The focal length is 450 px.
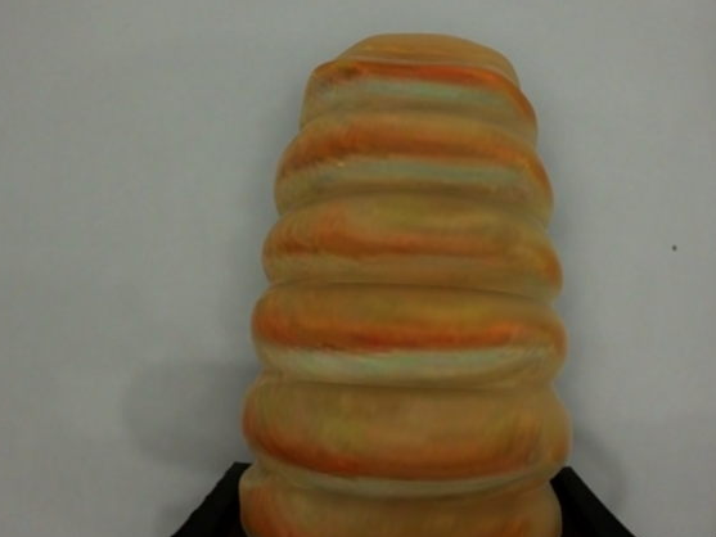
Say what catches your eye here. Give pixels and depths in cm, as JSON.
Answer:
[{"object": "long bread", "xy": [346, 510], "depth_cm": 6.6}]

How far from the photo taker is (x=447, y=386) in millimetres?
70

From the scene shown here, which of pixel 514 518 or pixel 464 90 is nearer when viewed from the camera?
pixel 514 518

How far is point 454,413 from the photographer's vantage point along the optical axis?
0.067 metres

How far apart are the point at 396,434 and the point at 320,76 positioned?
75 millimetres

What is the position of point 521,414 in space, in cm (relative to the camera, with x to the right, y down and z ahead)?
(2.7, 2.4, 6.9)

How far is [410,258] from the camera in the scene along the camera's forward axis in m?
0.074

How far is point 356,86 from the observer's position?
0.089 metres

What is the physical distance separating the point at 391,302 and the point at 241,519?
5.1 centimetres

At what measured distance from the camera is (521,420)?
68mm

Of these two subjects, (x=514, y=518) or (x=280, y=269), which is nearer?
(x=514, y=518)

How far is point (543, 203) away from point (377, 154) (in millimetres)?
37

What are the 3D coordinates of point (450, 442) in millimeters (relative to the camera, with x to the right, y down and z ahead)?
(14, 27, 65)

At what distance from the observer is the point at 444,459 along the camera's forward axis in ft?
0.208

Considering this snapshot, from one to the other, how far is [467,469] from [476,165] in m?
0.052

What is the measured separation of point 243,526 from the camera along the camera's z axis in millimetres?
75

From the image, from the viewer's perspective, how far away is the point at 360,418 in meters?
0.068
